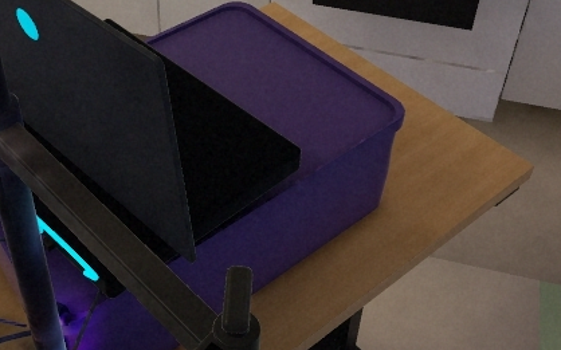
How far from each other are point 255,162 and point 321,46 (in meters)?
0.628

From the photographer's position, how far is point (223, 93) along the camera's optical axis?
1.153 meters

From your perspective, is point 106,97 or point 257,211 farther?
point 257,211

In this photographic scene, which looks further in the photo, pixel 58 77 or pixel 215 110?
pixel 215 110

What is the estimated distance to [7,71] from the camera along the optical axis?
91.3 cm

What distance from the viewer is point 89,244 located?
53.5 cm

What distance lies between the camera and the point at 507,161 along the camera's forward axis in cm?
133.1

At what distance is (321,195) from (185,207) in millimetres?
356

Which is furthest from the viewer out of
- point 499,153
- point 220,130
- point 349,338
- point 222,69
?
point 349,338

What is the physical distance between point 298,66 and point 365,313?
3.592 ft

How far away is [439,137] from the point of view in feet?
4.474

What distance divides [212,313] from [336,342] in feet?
4.933

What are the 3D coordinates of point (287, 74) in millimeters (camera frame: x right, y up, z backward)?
(11, 145, -1191)

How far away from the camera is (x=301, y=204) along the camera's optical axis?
1.069 metres

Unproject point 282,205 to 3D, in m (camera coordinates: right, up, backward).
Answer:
(0.002, -0.038, -1.035)

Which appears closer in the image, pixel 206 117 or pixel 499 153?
pixel 206 117

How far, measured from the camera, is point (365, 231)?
1.209 metres

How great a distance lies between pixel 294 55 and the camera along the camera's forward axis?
48.20 inches

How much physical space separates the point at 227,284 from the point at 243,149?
0.541 metres

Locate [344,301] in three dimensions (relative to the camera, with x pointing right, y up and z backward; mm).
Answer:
(85, -168, -1118)

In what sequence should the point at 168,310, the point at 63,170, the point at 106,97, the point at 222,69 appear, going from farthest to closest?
the point at 222,69
the point at 106,97
the point at 63,170
the point at 168,310

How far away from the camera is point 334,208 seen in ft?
3.746

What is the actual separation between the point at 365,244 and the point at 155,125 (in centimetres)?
55.8
